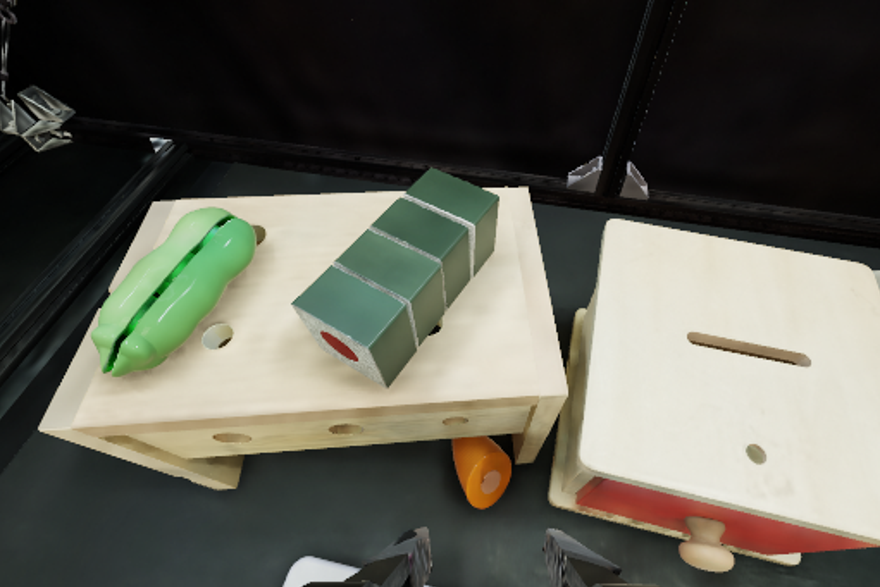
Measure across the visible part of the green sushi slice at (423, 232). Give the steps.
Real span ≈ 4.8 cm
Edge pixels: (394, 201), (468, 282)
Span in pixels = √((468 - 394)² + (282 - 201)²) = 110 px
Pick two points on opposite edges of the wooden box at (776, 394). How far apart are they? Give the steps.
Real span ≈ 17.5 cm
Edge pixels: (747, 555), (802, 253)
Span in pixels = √((802 - 747)² + (555 - 253)²) = 307 px
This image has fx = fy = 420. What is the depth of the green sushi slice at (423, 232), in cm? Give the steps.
Distance = focal length · real span / span in pixels = 420 · 4.8 / 110 = 18.3 cm
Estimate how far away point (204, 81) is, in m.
0.391
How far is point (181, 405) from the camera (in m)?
0.165
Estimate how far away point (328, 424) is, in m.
0.194
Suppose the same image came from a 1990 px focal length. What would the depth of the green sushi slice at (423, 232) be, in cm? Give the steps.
Distance = focal length · real span / span in pixels = 1990 · 4.8 / 110 = 86.8 cm
